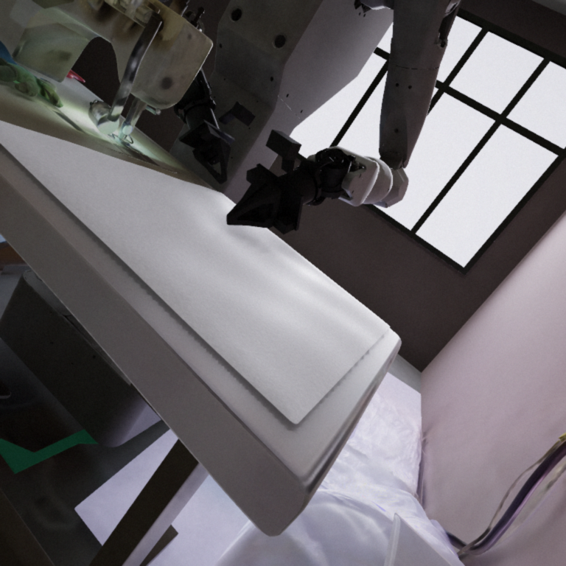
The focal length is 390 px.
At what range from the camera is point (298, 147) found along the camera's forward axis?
1.794 ft

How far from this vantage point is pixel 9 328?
1049mm

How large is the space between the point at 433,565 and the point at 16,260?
1459 millimetres

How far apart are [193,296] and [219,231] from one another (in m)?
0.24

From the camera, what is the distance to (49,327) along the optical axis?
3.270ft

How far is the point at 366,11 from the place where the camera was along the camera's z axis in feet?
3.01

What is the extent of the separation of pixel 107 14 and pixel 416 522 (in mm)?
1375

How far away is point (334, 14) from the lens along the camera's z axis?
2.695 ft

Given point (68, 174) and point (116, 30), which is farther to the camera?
point (116, 30)

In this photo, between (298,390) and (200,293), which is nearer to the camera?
(298,390)

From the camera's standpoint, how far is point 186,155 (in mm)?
948

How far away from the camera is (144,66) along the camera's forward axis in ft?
2.00

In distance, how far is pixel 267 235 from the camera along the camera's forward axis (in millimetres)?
721

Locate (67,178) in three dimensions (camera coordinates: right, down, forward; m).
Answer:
(-0.208, -0.100, 0.378)

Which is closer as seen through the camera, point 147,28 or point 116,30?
point 147,28

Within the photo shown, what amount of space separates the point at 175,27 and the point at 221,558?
907 mm

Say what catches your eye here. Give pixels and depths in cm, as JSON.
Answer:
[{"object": "white sheet", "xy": [158, 214], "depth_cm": 45.2}, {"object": "green work glove", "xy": [32, 88], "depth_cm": 57.0}]

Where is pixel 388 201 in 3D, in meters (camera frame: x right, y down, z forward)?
(0.268, -0.208, 1.002)
